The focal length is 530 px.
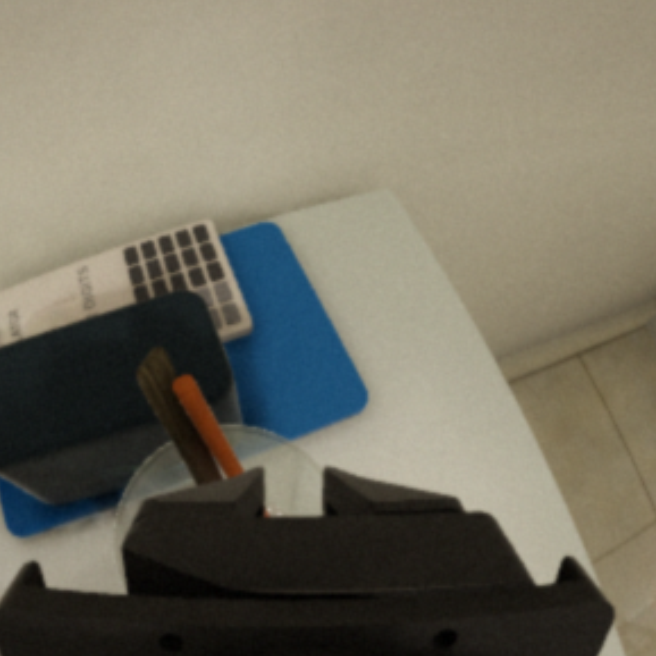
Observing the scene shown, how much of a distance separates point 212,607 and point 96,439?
182 millimetres

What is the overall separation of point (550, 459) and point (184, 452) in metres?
1.09

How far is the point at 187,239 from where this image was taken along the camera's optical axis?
14.30 inches

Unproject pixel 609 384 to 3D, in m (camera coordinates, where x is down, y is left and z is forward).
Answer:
(0.119, -0.703, 1.193)

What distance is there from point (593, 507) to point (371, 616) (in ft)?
3.88

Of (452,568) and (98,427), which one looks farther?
(98,427)

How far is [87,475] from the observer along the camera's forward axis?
0.25m

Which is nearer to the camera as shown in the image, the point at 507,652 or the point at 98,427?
the point at 507,652

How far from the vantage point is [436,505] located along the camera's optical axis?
3.76 inches

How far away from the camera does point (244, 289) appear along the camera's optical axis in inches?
14.13

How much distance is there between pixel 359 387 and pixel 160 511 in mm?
245

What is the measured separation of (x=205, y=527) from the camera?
8.6 cm

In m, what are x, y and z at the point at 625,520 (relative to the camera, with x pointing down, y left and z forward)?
(0.409, -0.689, 1.022)

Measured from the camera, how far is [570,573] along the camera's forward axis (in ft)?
0.25

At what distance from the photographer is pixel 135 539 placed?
8.1 centimetres

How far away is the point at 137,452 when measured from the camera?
9.91 inches

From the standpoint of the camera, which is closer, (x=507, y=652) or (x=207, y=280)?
(x=507, y=652)
